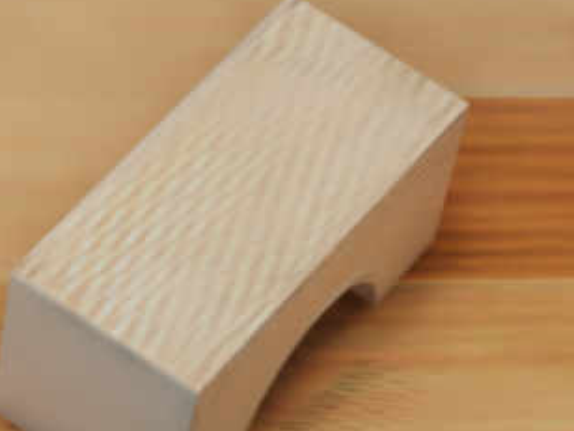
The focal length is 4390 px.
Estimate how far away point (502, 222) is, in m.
0.592
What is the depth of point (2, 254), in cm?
57.4
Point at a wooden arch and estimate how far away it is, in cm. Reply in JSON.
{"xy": [315, 111], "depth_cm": 55.9}
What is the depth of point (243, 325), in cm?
53.6
